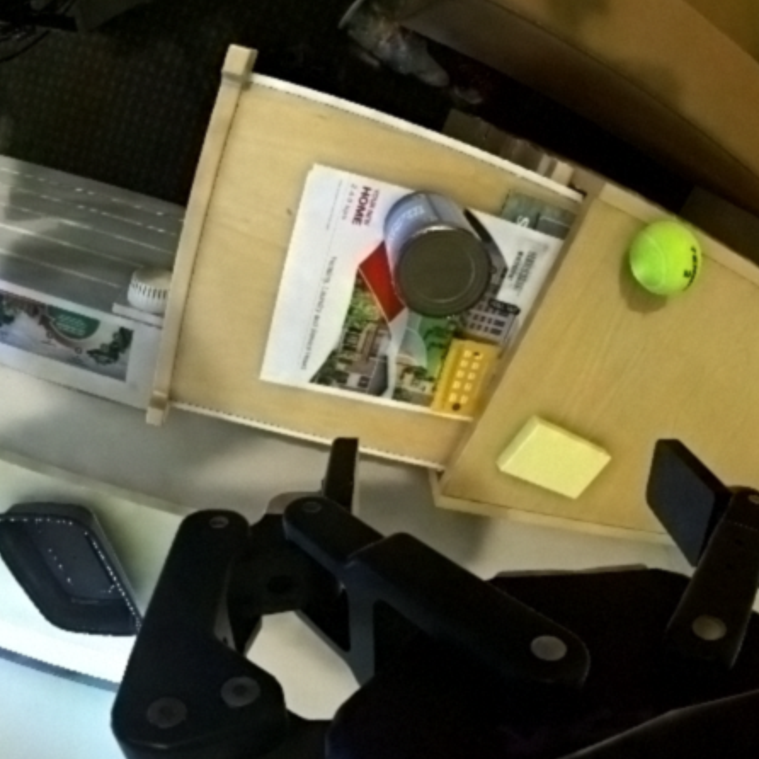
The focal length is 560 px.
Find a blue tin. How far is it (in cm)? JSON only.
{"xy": [445, 278], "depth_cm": 41.0}
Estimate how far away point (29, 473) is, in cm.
49.8
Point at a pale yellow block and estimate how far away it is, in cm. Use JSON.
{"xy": [559, 453], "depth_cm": 59.3}
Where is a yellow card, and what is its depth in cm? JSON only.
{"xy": [460, 361], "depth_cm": 57.4}
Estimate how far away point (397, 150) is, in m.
0.46
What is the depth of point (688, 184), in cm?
112.1
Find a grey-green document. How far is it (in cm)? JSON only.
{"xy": [526, 215], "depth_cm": 50.0}
